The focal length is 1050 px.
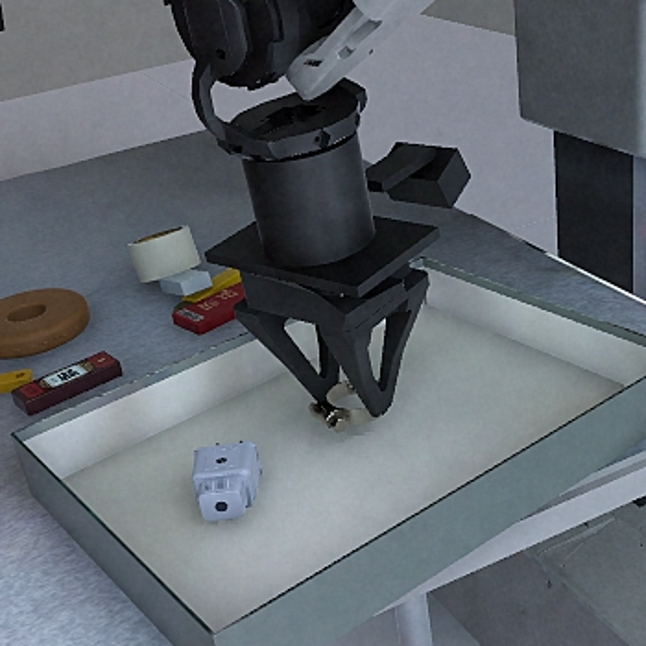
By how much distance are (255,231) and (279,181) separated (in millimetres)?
71

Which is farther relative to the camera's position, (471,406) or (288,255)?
(471,406)

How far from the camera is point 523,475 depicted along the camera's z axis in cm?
48.6

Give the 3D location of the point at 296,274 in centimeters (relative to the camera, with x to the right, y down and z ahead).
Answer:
(-1.3, -2.3, 50.1)

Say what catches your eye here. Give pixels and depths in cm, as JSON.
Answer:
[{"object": "metal hose clamp", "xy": [360, 418], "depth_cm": 56.3}, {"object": "plug adapter", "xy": [215, 471], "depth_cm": 52.6}, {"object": "white tape roll", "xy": [178, 255], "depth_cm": 79.5}]

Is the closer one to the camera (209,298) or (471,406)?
(471,406)

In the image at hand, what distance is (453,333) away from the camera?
0.67m

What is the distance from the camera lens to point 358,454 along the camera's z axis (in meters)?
0.56

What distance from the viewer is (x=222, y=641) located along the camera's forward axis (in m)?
0.40

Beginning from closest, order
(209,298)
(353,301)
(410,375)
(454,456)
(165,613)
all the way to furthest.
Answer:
(165,613)
(353,301)
(454,456)
(410,375)
(209,298)

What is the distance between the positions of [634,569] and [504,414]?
38.3cm

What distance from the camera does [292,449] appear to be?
57.7 cm

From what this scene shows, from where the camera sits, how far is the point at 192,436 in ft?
1.98

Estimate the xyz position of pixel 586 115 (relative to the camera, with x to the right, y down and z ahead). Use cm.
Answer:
(20.9, -16.5, 83.2)

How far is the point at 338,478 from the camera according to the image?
54.5 centimetres

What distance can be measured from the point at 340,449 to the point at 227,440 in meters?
0.07

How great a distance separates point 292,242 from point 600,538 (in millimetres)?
555

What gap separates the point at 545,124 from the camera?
0.89 metres
